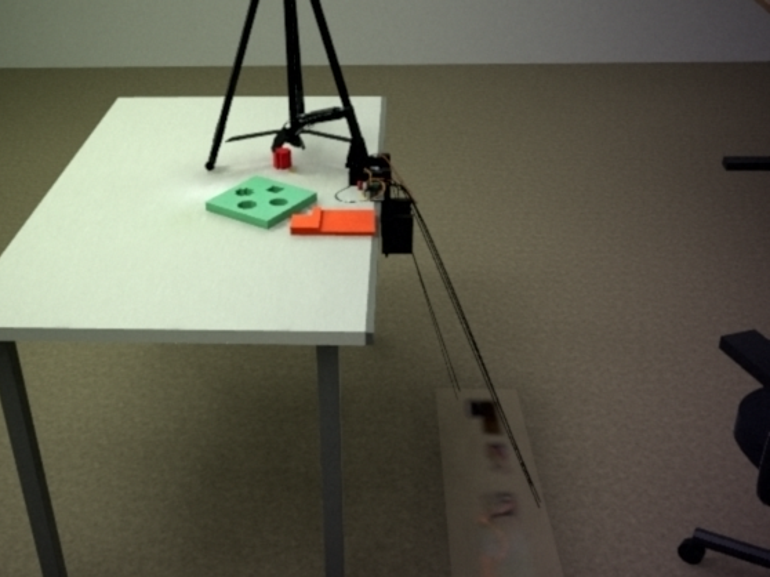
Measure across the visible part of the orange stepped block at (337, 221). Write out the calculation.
Physical size ≈ 17.0 cm
Edge pixels: (291, 221), (373, 221)
Size in the image = 373 − 291 = 82 px
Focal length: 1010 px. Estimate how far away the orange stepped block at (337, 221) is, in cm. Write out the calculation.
Depth = focal length × physical size ÷ size in the image = 1010 × 17.0 ÷ 82 = 209.4 cm
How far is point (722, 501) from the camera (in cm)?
242.8
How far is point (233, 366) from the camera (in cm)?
298.8
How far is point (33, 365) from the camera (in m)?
3.023
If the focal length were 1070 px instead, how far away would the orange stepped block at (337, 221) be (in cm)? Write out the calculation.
Depth = focal length × physical size ÷ size in the image = 1070 × 17.0 ÷ 82 = 221.8 cm
